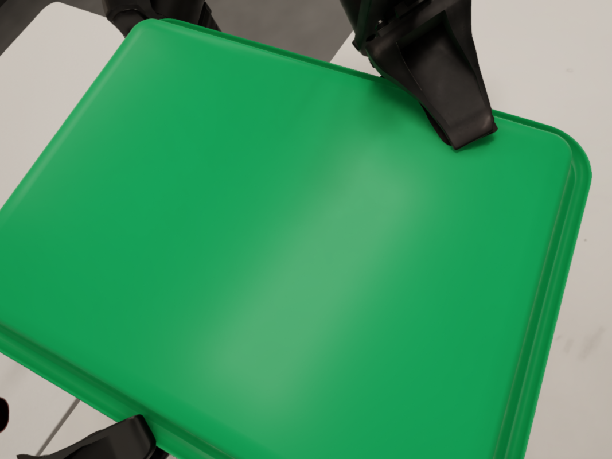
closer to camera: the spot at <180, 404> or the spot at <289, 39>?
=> spot at <180, 404>
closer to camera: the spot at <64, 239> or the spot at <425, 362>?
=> spot at <425, 362>
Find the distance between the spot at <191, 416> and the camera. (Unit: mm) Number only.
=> 173
